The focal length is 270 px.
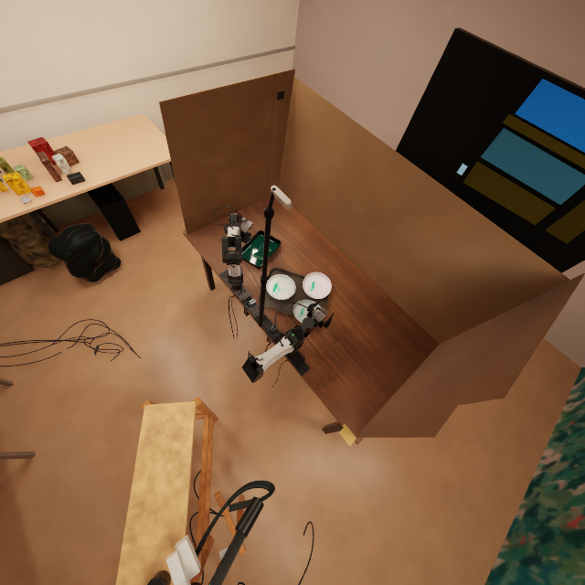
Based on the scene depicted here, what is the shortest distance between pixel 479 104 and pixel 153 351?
2.441 metres

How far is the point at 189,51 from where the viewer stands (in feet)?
7.895

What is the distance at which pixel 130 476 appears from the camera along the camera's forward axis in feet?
5.817

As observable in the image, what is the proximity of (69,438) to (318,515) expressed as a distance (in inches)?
68.17

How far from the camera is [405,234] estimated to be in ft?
4.848

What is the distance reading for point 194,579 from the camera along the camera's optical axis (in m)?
1.133

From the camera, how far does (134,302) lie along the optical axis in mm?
2363

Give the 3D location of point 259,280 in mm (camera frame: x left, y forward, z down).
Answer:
(213, 1744, -79)

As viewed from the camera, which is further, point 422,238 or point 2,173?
point 2,173

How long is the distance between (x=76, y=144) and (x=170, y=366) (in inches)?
74.96

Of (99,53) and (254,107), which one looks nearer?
(254,107)

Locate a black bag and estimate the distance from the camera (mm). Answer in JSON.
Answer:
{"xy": [77, 255], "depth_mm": 2072}

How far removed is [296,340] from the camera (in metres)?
1.324

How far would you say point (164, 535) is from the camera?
1026mm

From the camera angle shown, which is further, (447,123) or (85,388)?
(85,388)

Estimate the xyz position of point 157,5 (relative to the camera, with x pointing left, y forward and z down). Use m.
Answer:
(1.013, 2.057, -2.160)

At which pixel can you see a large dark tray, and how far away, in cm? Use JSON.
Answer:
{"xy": [299, 293], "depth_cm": 173.0}

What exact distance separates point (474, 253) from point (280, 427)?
1689 millimetres

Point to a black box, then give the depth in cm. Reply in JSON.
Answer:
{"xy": [114, 218], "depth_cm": 243.3}

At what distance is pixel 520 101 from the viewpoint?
0.926 m
